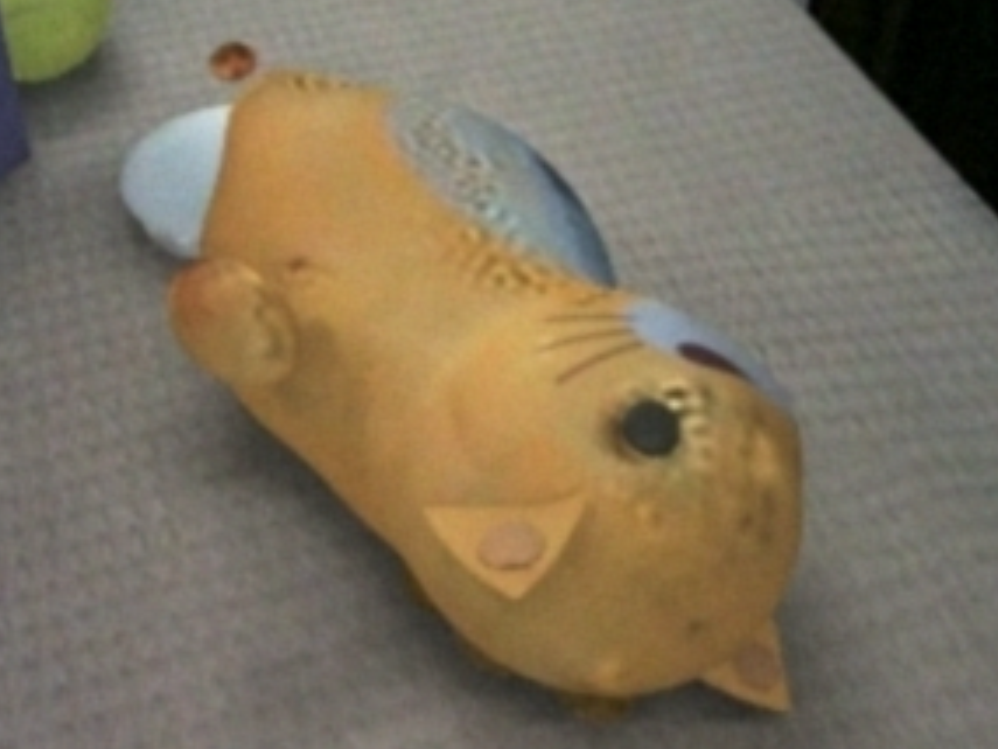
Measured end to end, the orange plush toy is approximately 20.2 centimetres.
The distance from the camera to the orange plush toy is 33.2 centimetres.
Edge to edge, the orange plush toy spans 8.6 centimetres.
